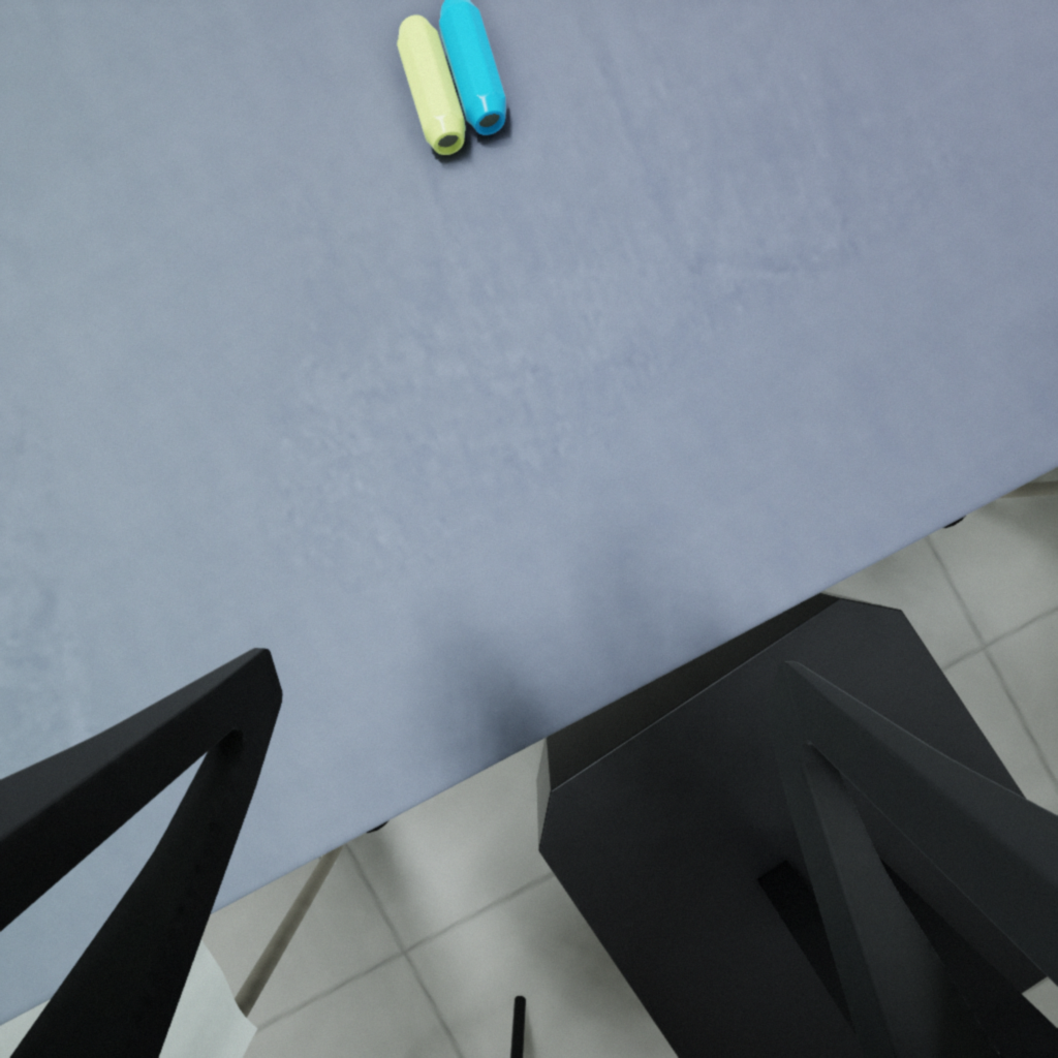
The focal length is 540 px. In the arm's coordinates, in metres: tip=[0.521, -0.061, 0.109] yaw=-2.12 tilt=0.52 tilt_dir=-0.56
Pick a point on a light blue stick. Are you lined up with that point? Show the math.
Light blue stick: pixel (472, 57)
Going straight down, the gripper lands at: (526, 588)
Error right in the picture ≈ -0.028 m
Error up in the picture ≈ 0.224 m
Picture right, in the arm's axes = (cos(yaw), sin(yaw)) = (cos(-2.12), sin(-2.12)) = (-0.522, -0.853)
Picture up, in the arm's axes = (-sin(yaw), cos(yaw)) = (0.853, -0.522)
Move = error right × picture right + error up × picture up = -0.028 × (-0.522, -0.853) + 0.224 × (0.853, -0.522) = (0.206, -0.093) m
Target = tip + move = (0.521, -0.061) + (0.206, -0.093) = (0.727, -0.154) m
Distance to move = √(0.206² + (-0.093)²) = 0.226 m
Lined up (within 0.02 m)? 0.226 ≥ 0.02, so no
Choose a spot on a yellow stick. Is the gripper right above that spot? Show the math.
Yellow stick: pixel (413, 44)
Going straight down, the gripper lands at: (526, 588)
Error right in the picture ≈ -0.052 m
Error up in the picture ≈ 0.229 m
Picture right, in the arm's axes = (cos(yaw), sin(yaw)) = (cos(-2.12), sin(-2.12)) = (-0.522, -0.853)
Picture up, in the arm's axes = (-sin(yaw), cos(yaw)) = (0.853, -0.522)
Move = error right × picture right + error up × picture up = -0.052 × (-0.522, -0.853) + 0.229 × (0.853, -0.522) = (0.222, -0.075) m
Target = tip + move = (0.521, -0.061) + (0.222, -0.075) = (0.743, -0.136) m
Distance to move = √(0.222² + (-0.075)²) = 0.234 m
Lined up (within 0.02 m)? 0.234 ≥ 0.02, so no
